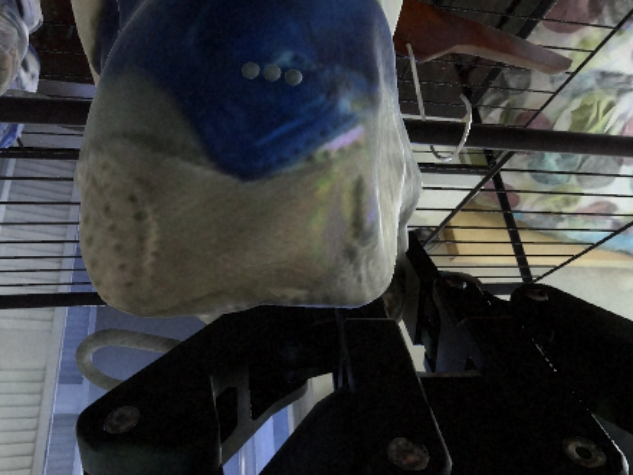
Check whether the distance from the camera to pixel (140, 377) exceeds 200 millimeters. True or false? False
Along the viewing direction, how far away is the wooden clothes hanger at (427, 29)? Answer in a sentence. The wooden clothes hanger at (427, 29) appears at a camera distance of 349 millimeters.
How distant is pixel (176, 441) from the wooden clothes hanger at (427, 29)? Reply in plain English. Straight-line distance, the wooden clothes hanger at (427, 29) to pixel (176, 441): 344 millimeters.
How far is pixel (99, 383) from where the picture was taken? Tell me briefly. In camera coordinates, pixel (99, 383) has a depth of 168 millimeters.
Tell me the distance between the camera and pixel (445, 314). Tell me briefly. Along the camera's viewing axis, pixel (445, 314) is 116 millimeters out.
